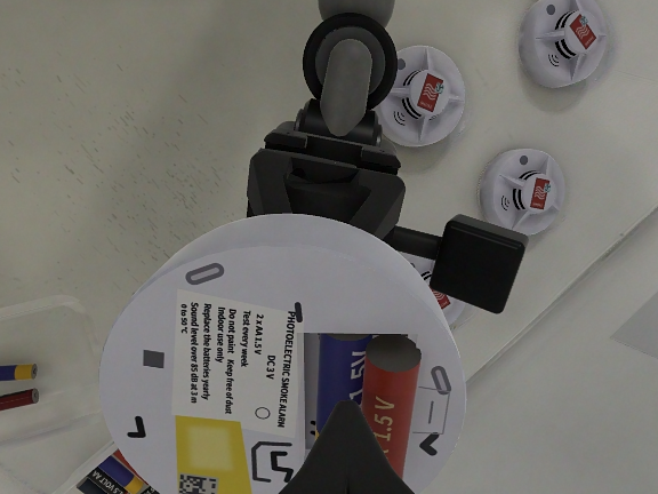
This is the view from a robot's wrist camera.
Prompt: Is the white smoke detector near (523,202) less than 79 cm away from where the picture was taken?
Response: Yes.

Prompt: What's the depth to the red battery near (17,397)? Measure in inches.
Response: I'd say 16.6 in.

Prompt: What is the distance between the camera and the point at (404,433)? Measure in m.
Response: It's roughly 0.117 m from the lens.

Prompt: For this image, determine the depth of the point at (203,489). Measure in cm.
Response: Maybe 13.3 cm.

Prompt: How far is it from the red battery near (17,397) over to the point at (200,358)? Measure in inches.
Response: Looks like 16.0 in.

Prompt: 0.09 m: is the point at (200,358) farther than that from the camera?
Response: Yes.

